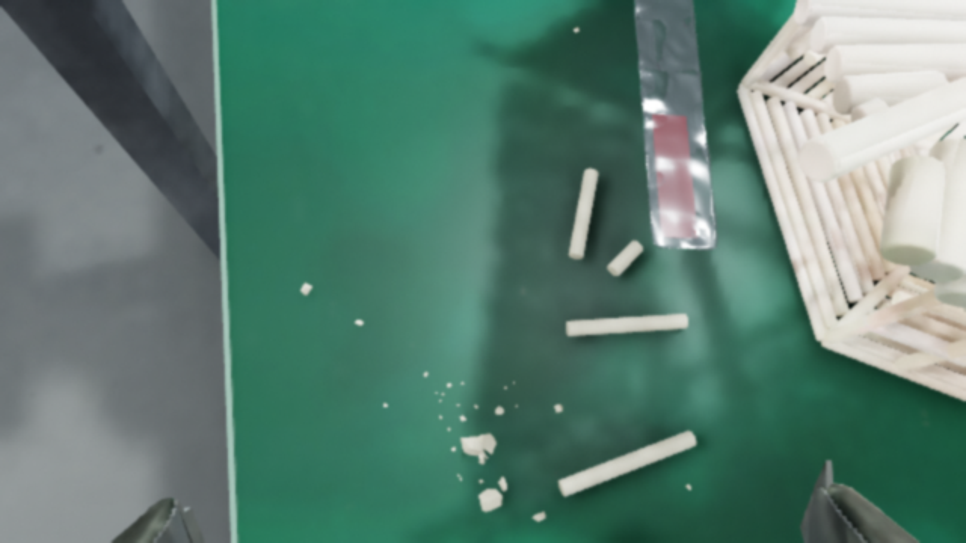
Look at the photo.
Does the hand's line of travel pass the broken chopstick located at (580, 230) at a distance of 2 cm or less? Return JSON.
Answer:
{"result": false}
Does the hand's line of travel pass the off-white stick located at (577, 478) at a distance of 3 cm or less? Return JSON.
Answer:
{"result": false}
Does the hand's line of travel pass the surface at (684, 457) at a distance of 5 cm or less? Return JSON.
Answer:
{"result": false}
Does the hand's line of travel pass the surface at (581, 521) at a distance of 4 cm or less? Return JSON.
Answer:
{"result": false}
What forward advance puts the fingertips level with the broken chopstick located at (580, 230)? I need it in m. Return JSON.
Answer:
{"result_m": 0.118}
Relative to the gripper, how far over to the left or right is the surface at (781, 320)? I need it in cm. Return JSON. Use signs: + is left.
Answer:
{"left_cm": -8.9}
